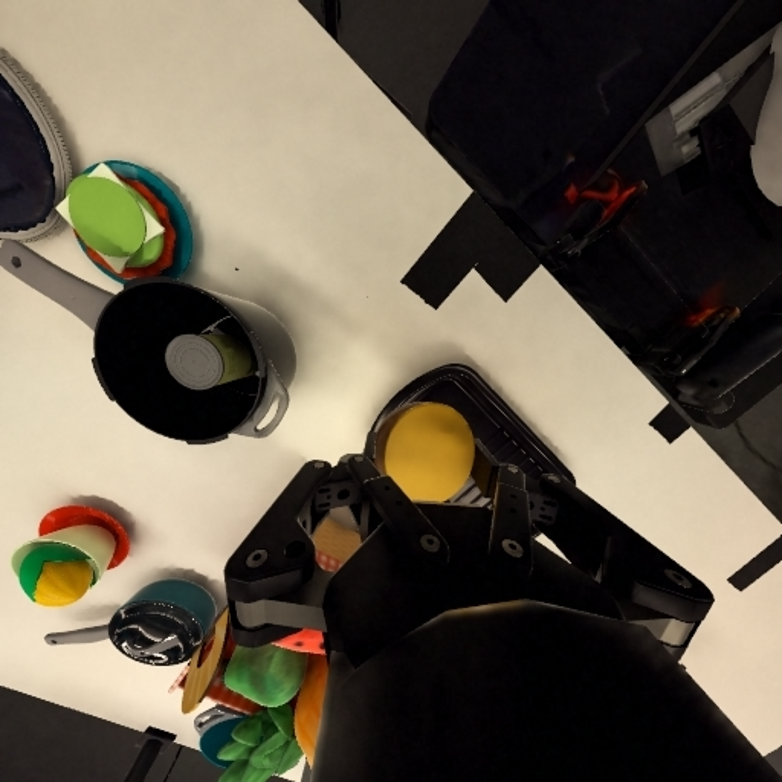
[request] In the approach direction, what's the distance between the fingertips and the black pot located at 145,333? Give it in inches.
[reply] 1.5
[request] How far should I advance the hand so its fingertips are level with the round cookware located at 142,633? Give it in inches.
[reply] 2.1
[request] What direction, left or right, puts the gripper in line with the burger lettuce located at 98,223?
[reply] left
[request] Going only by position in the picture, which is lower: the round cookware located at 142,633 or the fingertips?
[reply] the round cookware located at 142,633
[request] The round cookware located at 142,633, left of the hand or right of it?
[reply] left
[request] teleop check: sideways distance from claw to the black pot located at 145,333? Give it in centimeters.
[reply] left 21.8
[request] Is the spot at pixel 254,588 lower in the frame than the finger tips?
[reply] yes
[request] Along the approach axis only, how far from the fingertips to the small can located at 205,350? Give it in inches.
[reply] 1.1
